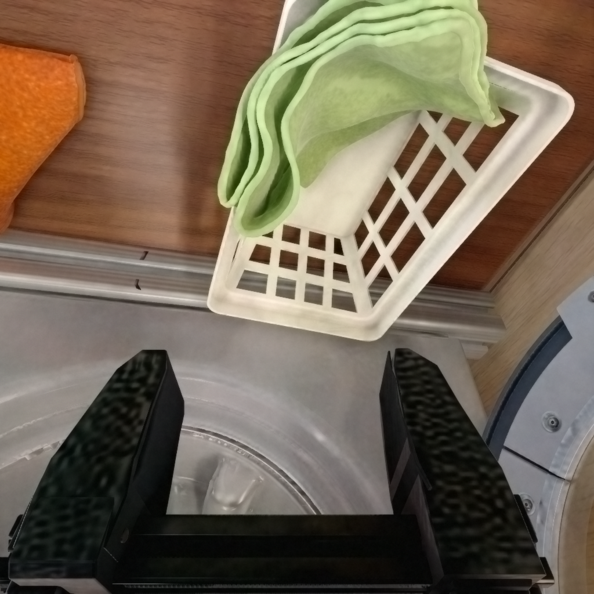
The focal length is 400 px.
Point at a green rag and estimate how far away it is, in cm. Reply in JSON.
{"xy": [285, 139], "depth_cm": 12.1}
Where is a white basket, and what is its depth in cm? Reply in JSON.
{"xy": [357, 166], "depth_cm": 21.5}
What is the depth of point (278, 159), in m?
0.129
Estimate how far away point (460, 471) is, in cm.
7.5
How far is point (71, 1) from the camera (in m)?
0.160
